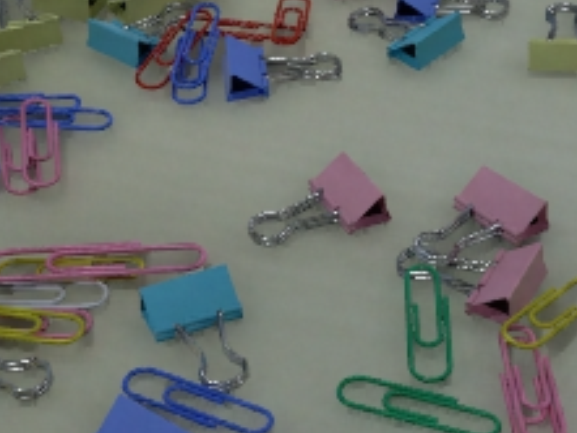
**Question:** What's the camera's distance to point x=16, y=58? Measure in inches.
**Answer:** roughly 16.2 inches

**Question:** Of point x=189, y=382 and point x=199, y=11, which sits deeper in the scene?
**Answer:** point x=199, y=11

**Question:** If I'm looking through this camera, how far away is point x=3, y=84? Measure in inches.
**Answer:** roughly 16.2 inches

**Question:** Give the depth of point x=22, y=191 relative to the camera. Measure in inches.
**Answer:** roughly 14.7 inches

**Question:** Check which of point x=314, y=189 and point x=144, y=403 is farther from the camera.
**Answer:** point x=314, y=189

**Question:** What's the as-the-crow-flies distance from point x=144, y=403 to point x=199, y=11? Measure in inches.
**Answer:** roughly 5.6 inches

